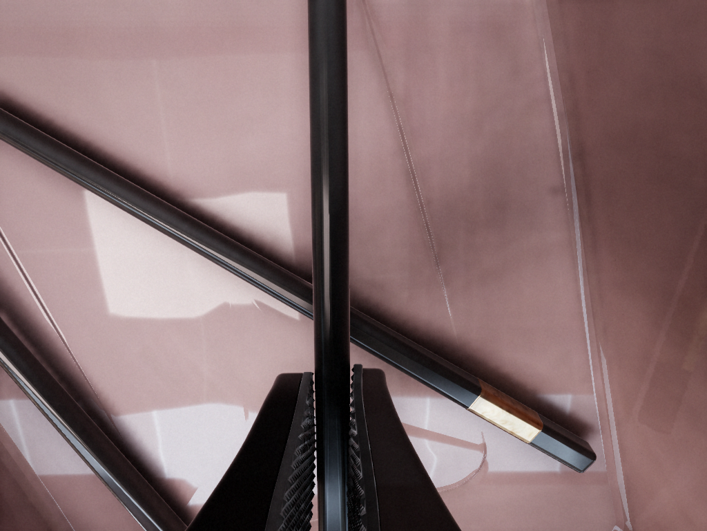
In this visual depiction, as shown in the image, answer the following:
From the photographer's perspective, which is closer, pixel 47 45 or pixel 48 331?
pixel 47 45

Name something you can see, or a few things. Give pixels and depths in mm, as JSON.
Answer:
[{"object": "black chopstick", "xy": [29, 377], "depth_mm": 115}]

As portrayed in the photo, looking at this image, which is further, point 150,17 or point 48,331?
point 48,331

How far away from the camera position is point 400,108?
10.0 cm

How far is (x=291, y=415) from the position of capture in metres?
0.075

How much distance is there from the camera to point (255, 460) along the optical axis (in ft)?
0.217

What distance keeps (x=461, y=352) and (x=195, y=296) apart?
0.069 meters

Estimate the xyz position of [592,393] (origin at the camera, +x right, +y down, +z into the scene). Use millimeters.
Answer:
(63, 34, 125)

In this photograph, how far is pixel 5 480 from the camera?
0.433 ft

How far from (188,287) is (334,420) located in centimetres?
5.2

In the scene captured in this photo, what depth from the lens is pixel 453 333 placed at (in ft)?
0.392

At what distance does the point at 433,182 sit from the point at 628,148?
0.038 meters

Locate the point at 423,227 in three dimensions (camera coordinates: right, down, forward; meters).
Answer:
(0.016, -0.009, 0.110)

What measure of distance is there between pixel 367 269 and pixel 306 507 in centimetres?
5.3

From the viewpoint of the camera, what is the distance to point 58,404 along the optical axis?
119 millimetres

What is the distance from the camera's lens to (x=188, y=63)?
99 millimetres

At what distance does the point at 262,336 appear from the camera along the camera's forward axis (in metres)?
0.121

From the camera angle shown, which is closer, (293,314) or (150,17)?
(150,17)
